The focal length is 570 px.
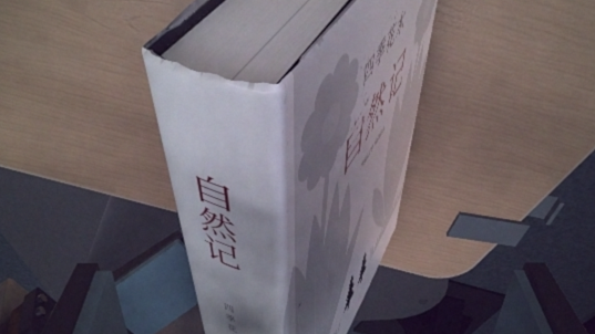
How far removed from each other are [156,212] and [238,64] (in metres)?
0.353

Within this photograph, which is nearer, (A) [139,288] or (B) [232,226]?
(B) [232,226]

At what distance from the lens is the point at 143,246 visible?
44.2 centimetres

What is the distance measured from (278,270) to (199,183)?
0.122 ft

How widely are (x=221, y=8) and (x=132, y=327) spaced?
0.135 meters

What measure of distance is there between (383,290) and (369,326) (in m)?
0.910

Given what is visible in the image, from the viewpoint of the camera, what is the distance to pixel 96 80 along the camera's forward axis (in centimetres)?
30.6

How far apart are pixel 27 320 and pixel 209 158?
12.8 cm

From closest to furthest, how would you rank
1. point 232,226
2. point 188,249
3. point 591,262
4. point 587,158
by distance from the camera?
1. point 232,226
2. point 188,249
3. point 587,158
4. point 591,262

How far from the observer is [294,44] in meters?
0.140

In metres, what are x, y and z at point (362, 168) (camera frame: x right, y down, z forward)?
(0.025, 0.001, 0.216)

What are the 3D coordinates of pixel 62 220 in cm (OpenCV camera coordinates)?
(-27.7, 6.3, 66.7)

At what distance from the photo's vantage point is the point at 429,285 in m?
0.736

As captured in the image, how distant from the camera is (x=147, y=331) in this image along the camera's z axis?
0.742 feet

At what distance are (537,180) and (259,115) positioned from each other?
273 millimetres

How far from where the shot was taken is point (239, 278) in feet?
0.578

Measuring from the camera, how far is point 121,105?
12.54 inches

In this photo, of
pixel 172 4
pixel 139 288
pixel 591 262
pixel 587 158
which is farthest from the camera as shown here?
pixel 591 262

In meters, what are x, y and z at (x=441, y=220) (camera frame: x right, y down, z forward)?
(0.096, 0.036, 0.380)

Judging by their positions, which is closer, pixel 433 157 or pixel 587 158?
pixel 433 157

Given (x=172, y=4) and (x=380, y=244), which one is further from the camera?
(x=380, y=244)

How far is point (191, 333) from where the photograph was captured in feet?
1.312

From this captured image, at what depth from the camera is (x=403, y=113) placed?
0.259m
